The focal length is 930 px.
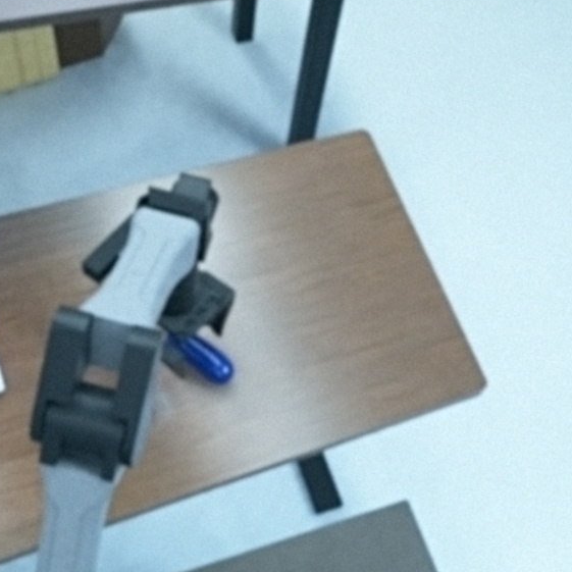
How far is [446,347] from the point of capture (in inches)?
48.84

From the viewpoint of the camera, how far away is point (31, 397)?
1145 mm

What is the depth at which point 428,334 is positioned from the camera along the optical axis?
1.247m

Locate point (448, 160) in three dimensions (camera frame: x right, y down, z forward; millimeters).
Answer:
(404, -312, 2334)

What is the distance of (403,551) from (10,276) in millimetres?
615

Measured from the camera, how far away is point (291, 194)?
1332 mm

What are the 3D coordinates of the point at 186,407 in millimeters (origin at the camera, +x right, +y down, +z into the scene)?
(-126, 153, 1161)

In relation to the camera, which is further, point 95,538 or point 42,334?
point 42,334

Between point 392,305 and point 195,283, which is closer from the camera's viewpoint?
point 195,283

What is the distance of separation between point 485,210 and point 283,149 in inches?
40.47

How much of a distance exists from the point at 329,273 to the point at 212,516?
0.771 meters

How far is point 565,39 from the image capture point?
257.4cm

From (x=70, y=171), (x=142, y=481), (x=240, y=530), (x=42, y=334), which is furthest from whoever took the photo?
(x=70, y=171)

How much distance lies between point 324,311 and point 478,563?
871 mm

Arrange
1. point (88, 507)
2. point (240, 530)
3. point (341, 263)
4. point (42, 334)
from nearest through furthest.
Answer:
point (88, 507) < point (42, 334) < point (341, 263) < point (240, 530)

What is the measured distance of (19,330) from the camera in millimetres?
1187

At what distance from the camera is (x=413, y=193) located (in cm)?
227.5

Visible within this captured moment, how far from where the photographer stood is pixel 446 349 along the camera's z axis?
1.239 m

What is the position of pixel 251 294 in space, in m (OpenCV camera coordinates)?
(-0.047, 0.011, 1.248)

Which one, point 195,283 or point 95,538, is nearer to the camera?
point 95,538

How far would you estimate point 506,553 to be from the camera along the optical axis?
1870mm

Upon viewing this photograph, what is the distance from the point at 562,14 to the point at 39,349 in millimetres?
1984

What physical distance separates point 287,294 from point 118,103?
4.028ft
